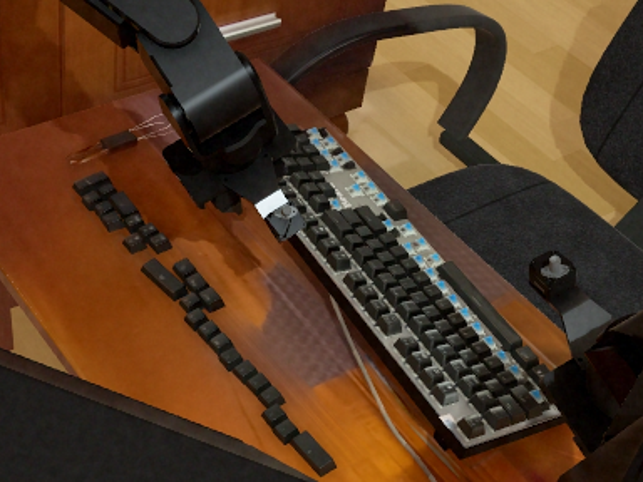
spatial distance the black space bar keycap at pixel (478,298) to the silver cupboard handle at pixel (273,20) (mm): 524
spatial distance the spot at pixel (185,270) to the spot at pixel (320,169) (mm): 192
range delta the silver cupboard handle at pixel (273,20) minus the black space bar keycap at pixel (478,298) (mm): 350
